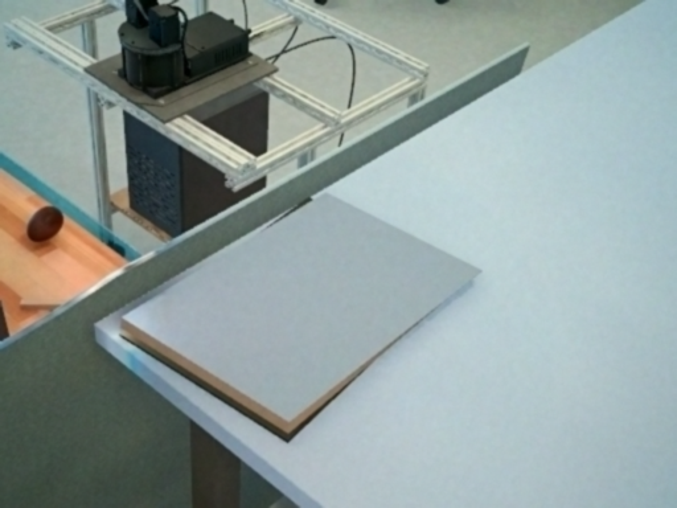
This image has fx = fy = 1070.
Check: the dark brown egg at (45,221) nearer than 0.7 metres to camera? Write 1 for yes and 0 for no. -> 0
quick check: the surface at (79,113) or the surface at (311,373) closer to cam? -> The closer one is the surface at (311,373).
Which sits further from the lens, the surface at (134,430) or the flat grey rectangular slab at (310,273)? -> The surface at (134,430) lies farther out.
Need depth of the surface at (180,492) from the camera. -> I'd estimate 1.51 metres.
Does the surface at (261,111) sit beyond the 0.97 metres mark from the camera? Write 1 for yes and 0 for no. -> 1
